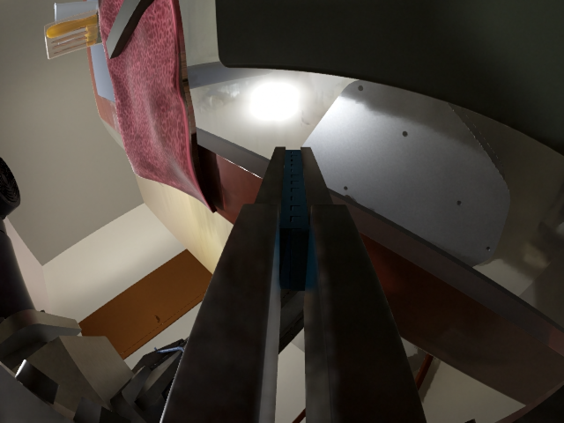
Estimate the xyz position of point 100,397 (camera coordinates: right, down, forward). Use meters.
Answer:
(-0.142, 0.146, 0.114)

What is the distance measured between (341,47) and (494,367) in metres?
0.267

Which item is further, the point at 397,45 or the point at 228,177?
the point at 228,177

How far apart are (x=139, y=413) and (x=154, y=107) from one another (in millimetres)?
339

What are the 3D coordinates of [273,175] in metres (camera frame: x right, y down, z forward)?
(-0.002, -0.009, 0.061)

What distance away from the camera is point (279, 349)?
42.5 centimetres

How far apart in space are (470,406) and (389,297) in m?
1.011

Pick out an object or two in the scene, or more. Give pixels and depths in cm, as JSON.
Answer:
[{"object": "pink patterned cloth", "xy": [144, 112], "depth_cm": 31.2}, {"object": "clear plastic container", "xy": [87, 25], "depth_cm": 24.7}]

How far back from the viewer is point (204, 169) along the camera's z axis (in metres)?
0.288

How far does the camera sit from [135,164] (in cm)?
39.7

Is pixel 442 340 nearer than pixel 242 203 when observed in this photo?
Yes

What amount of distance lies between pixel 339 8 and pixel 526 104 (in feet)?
0.268

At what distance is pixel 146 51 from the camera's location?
0.240 meters

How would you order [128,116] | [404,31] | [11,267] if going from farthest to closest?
[128,116], [11,267], [404,31]

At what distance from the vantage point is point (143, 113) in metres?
0.318

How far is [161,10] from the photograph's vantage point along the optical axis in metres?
0.183

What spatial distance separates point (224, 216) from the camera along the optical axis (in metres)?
0.310

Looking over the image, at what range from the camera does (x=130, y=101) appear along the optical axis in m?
0.341
